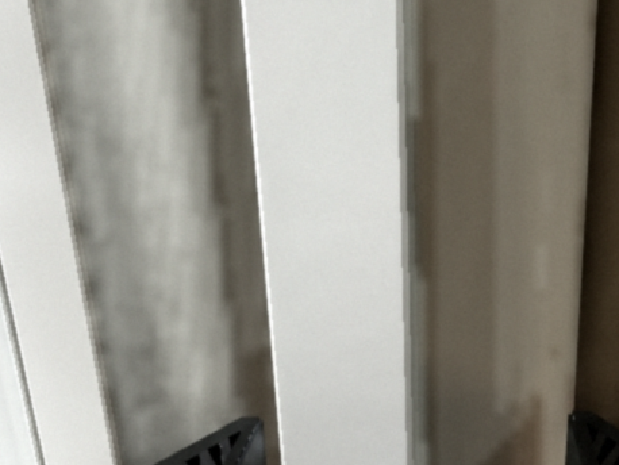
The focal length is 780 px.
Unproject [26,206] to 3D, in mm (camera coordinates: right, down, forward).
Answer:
(-37, -3, 115)

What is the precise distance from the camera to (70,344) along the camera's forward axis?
0.387ft

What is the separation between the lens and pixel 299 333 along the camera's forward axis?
0.283ft

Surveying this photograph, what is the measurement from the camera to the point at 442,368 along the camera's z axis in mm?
81

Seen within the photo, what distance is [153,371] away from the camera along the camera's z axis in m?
0.122

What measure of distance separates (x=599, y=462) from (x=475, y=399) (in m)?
0.019

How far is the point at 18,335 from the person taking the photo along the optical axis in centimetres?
12.7

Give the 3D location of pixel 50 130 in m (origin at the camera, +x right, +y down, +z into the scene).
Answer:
(-0.031, -0.013, 0.106)

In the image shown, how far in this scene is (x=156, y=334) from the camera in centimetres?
12.1

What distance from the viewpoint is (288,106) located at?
0.078 m

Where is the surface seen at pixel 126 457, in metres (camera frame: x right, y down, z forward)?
(-0.026, 0.033, 0.120)

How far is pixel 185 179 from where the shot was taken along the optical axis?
121 mm

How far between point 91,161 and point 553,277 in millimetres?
63

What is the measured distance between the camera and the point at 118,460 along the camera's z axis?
0.120 m
